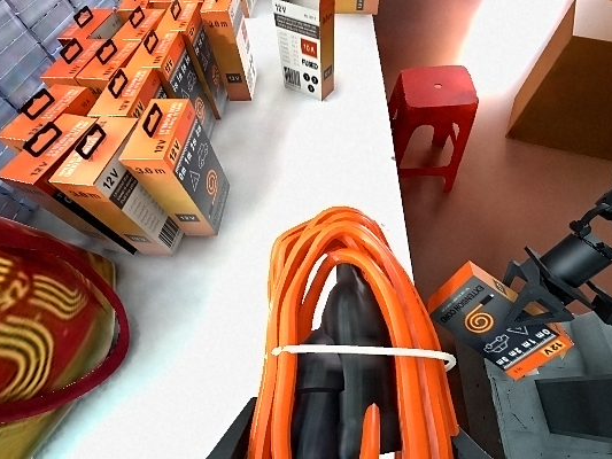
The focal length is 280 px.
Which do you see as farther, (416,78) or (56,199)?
(416,78)

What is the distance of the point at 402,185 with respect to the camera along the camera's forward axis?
1.418 meters

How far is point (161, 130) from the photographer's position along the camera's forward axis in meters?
0.335

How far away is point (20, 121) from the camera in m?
0.361

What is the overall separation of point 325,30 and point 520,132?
1525 mm

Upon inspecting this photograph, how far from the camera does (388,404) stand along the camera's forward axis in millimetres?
92

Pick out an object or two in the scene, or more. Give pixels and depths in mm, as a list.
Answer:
- orange coiled cord (379, 357): 97 mm
- extension cord box (485, 310): 414 mm
- upright box (103, 184): 309 mm

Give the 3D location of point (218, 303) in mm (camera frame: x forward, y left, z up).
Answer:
(399, 120, -104)

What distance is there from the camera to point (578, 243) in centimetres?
34.5

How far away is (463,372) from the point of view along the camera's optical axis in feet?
2.929

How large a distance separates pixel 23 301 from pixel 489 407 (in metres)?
0.988

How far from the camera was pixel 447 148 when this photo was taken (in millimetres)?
1528

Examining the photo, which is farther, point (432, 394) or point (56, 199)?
point (56, 199)

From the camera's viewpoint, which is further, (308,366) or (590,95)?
(590,95)

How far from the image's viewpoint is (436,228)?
1.272 meters

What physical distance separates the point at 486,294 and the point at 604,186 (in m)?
1.581

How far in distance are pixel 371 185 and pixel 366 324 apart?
16.24 inches

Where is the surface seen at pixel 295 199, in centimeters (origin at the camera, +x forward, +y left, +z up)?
(48.3, 1.5, 5.3)
